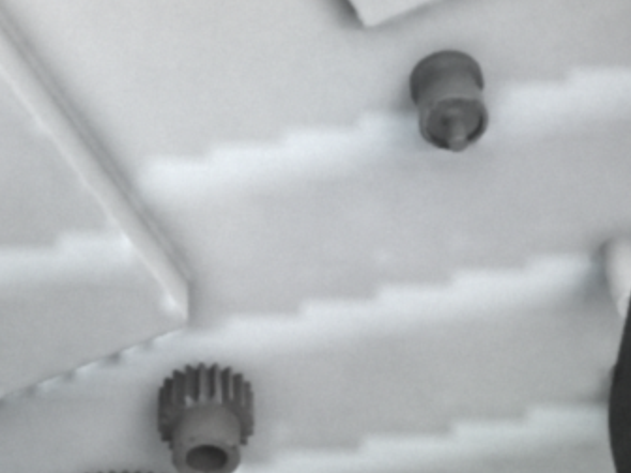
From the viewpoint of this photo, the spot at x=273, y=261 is 37.0 cm away.
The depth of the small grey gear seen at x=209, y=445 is 39.1 cm.
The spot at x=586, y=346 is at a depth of 39.2 cm.
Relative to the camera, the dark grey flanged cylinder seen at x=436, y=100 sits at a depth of 32.5 cm.
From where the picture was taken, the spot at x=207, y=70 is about 33.5 cm away.
